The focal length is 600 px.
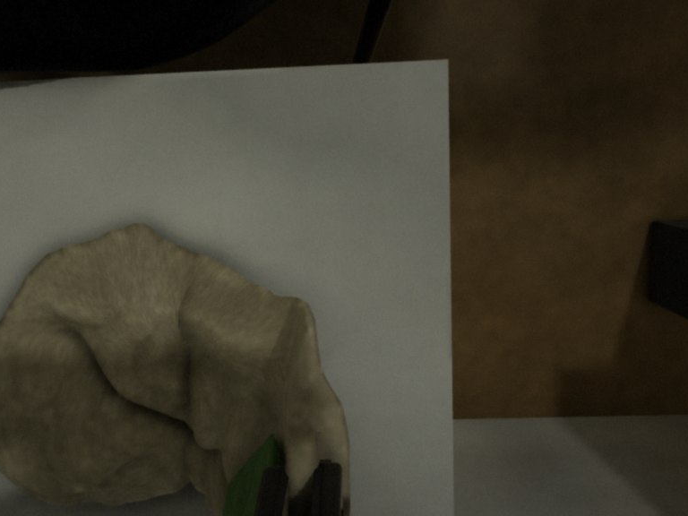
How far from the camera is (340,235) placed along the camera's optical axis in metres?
0.252

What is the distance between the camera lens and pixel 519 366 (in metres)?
1.008

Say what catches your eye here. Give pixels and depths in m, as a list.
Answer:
- beige cloth [99,365]: 0.244 m

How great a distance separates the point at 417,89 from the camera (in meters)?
0.241

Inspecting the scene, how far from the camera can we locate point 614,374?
39.84 inches

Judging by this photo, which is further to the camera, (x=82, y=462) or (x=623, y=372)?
(x=623, y=372)

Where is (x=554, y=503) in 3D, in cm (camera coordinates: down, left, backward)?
(31.8, -27.4, -78.3)

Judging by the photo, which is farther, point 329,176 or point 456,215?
point 456,215

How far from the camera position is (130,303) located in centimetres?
23.3

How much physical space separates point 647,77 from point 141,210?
906mm

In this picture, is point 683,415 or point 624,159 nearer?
point 624,159

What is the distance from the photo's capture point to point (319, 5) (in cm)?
90.0

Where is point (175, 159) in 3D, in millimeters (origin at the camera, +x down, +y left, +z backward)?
(-41, 69, -245)

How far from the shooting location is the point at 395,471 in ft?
0.893

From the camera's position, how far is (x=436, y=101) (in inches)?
9.53

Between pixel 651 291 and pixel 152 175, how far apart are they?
928 mm

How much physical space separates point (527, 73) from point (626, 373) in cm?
52.2

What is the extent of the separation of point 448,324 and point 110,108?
0.166m
